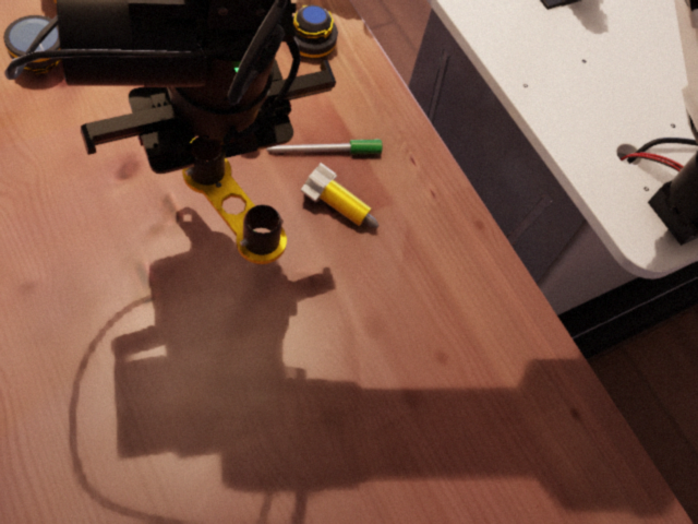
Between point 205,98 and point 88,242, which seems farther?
point 88,242

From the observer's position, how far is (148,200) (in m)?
0.684

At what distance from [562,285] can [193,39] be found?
2.915 feet

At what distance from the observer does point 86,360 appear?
607 mm

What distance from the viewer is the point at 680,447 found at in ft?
4.733

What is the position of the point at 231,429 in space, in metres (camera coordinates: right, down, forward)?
(-0.090, 0.129, 0.597)

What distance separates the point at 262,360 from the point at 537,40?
45.4cm

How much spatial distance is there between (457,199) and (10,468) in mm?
438

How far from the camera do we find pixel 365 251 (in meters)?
0.689

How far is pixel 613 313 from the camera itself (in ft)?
4.580

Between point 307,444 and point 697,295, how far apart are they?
1.108 meters

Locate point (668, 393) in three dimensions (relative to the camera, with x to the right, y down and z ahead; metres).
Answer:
(0.613, 0.252, 1.492)

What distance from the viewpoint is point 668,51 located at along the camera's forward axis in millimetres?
838

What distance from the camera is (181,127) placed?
509 mm

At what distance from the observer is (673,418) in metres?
1.468

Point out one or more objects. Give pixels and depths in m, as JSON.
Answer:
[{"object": "yellow bracket", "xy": [200, 176], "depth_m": 0.591}, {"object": "yellow cylinder", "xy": [349, 202], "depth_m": 0.685}]

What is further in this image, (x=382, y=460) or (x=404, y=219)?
(x=404, y=219)

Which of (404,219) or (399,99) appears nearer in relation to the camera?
(404,219)
